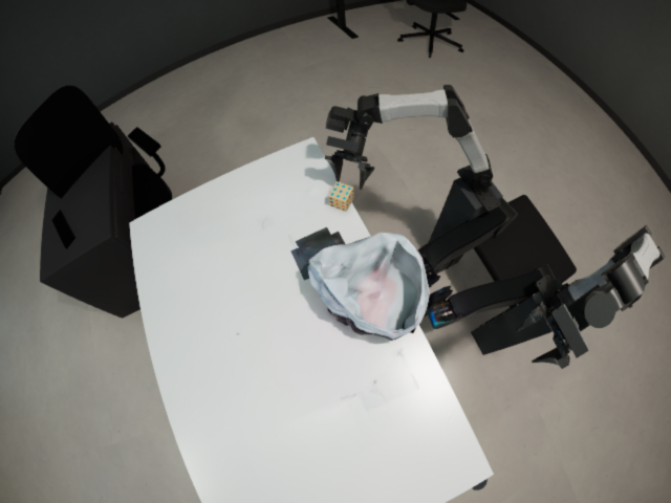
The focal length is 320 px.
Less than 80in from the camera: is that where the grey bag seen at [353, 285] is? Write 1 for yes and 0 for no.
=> 1
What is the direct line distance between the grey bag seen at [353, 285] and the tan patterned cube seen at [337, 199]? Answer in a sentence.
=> It's about 10.2in.
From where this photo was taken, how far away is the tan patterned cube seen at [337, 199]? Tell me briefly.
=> Estimated at 37.5in.
